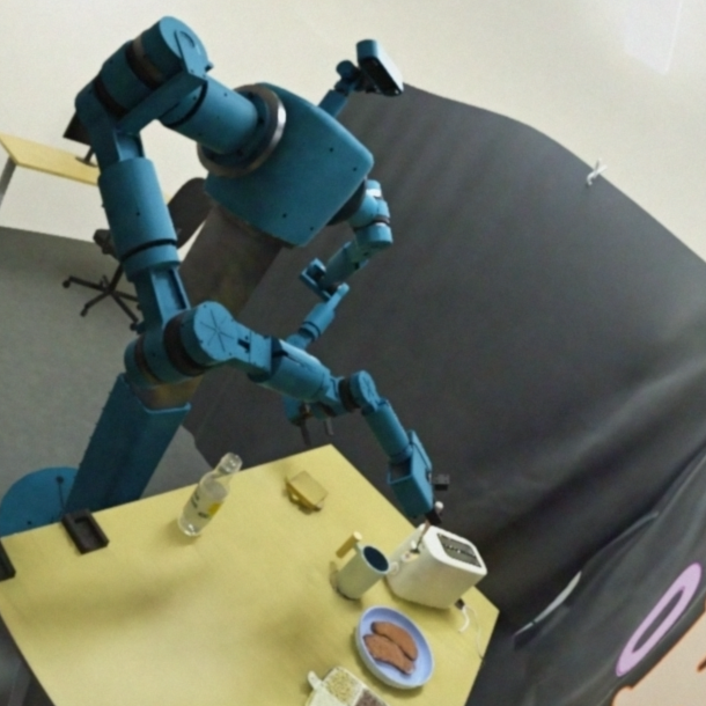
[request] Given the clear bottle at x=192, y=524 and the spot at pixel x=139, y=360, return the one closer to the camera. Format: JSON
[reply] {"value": "spot at pixel x=139, y=360"}
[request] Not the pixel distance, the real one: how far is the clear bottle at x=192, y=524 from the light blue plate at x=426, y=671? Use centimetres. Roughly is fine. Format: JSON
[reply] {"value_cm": 60}
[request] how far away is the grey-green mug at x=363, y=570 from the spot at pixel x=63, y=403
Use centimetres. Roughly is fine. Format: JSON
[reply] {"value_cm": 172}
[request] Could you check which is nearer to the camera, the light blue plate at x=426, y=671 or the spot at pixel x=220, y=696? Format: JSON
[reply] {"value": "spot at pixel x=220, y=696"}
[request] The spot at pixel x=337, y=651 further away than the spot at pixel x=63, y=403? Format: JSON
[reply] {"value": false}
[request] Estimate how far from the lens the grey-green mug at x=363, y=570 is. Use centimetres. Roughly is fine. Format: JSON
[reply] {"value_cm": 95}
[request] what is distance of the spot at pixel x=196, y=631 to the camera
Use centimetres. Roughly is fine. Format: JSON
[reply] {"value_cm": 66}
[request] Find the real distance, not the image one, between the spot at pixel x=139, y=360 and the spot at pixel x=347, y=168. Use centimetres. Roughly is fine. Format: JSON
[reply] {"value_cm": 54}
